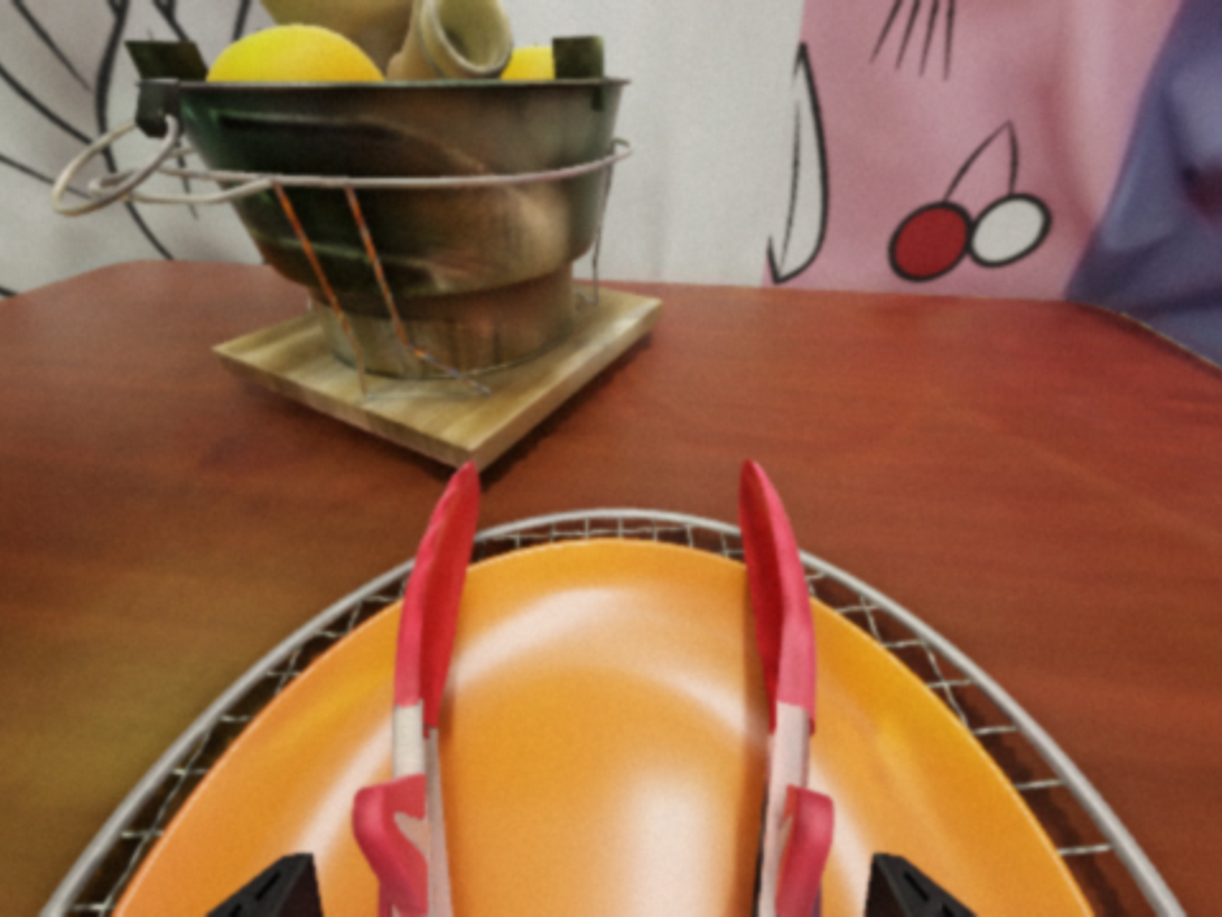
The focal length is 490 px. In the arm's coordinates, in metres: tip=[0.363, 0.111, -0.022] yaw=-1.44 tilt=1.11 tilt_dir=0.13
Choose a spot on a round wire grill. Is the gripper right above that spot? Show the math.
Round wire grill: pixel (1162, 908)
Going straight down, the gripper lands at: (597, 893)
Gap right in the image ≈ 0.128 m
Gap up in the image ≈ -0.004 m
Image right, in the arm's axes = (cos(yaw), sin(yaw)) = (cos(-1.44), sin(-1.44)) = (0.130, -0.991)
Image up, in the arm's axes = (-sin(yaw), cos(yaw)) = (0.991, 0.130)
Move = gap right × image right + gap up × image up = 0.128 × (0.130, -0.991) + (-0.004) × (0.991, 0.130) = (0.013, -0.127) m
New position = tip + move = (0.363, 0.111) + (0.013, -0.127) = (0.376, -0.016) m
Length of the move = √(0.013² + (-0.127)²) = 0.128 m
Lined up (within 0.02 m)? 0.128 ≥ 0.02, so no
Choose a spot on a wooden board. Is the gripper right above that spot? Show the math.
Wooden board: pixel (482, 426)
Going straight down, the gripper lands at: (597, 893)
Gap right in the image ≈ -0.058 m
Gap up in the image ≈ 0.168 m
Image right, in the arm's axes = (cos(yaw), sin(yaw)) = (cos(-1.44), sin(-1.44)) = (0.130, -0.991)
Image up, in the arm's axes = (-sin(yaw), cos(yaw)) = (0.991, 0.130)
Move = gap right × image right + gap up × image up = -0.058 × (0.130, -0.991) + 0.168 × (0.991, 0.130) = (0.159, 0.079) m
New position = tip + move = (0.363, 0.111) + (0.159, 0.079) = (0.522, 0.190) m
Length of the move = √(0.159² + 0.079²) = 0.178 m
Lined up (within 0.02 m)? 0.178 ≥ 0.02, so no
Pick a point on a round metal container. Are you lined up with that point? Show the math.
Round metal container: pixel (434, 222)
Going straight down, the gripper lands at: (597, 893)
Gap right in the image ≈ -0.071 m
Gap up in the image ≈ 0.198 m
Image right, in the arm's axes = (cos(yaw), sin(yaw)) = (cos(-1.44), sin(-1.44)) = (0.130, -0.991)
Image up, in the arm's axes = (-sin(yaw), cos(yaw)) = (0.991, 0.130)
Move = gap right × image right + gap up × image up = -0.071 × (0.130, -0.991) + 0.198 × (0.991, 0.130) = (0.187, 0.096) m
New position = tip + move = (0.363, 0.111) + (0.187, 0.096) = (0.550, 0.207) m
Length of the move = √(0.187² + 0.096²) = 0.210 m
Lined up (within 0.02 m)? 0.210 ≥ 0.02, so no
